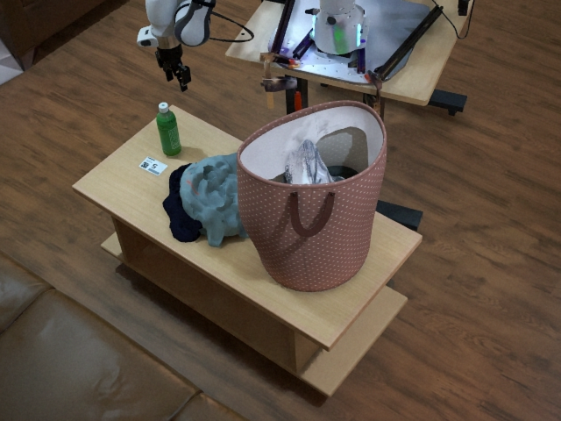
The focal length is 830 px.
From where the camera is, is the card at (x=157, y=167) the more distant one compared to the pink polka dot laundry bag at (x=329, y=217)? Yes or no? Answer: yes
camera to the dark navy cloth at (x=182, y=231) distance pls
I need it in feet. Round it. Answer: 8 feet
Which of pixel (x=429, y=241) and pixel (x=53, y=10) is at the front, depth-wise? Answer: pixel (x=429, y=241)
Is the green bottle at (x=171, y=126) out past 20 feet from the camera? Yes or no? Answer: no
What's the 3D distance the green bottle at (x=171, y=126) to pixel (x=518, y=355) (feet)? Round it. Answer: 5 feet
Looking at this photo, what's the depth of pixel (x=68, y=201) (feet)? Round it. Answer: 11 feet
